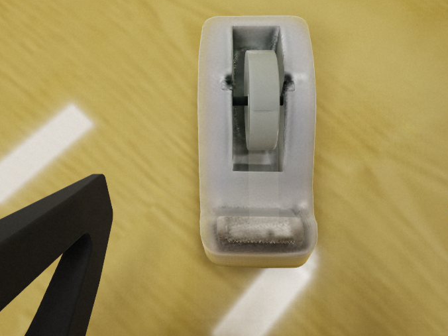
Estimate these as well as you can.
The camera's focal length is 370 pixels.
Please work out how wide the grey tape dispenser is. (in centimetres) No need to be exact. 5
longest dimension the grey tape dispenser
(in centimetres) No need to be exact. 12
